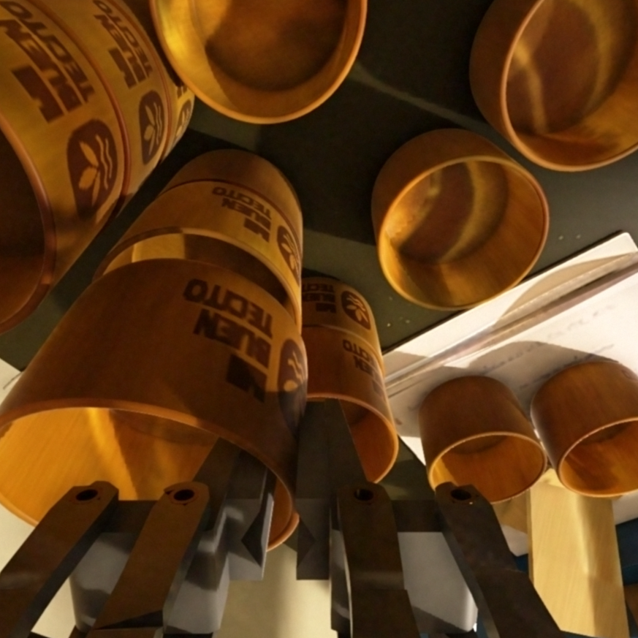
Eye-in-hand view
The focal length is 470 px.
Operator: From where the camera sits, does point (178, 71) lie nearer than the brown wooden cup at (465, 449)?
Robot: yes
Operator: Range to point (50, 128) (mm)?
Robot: 114 mm
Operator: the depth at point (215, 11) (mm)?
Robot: 225 mm
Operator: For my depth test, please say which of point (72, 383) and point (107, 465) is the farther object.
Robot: point (107, 465)
